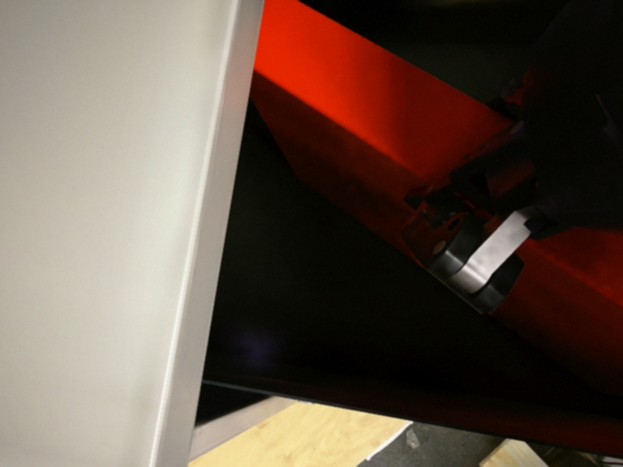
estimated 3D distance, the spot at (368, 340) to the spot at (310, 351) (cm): 5.2
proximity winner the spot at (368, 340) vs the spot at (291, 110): spot at (291, 110)
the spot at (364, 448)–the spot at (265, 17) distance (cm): 67.1
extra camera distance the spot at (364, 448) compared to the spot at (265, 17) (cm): 49.6
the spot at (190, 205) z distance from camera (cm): 16.2
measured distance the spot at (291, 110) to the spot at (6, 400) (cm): 20.4
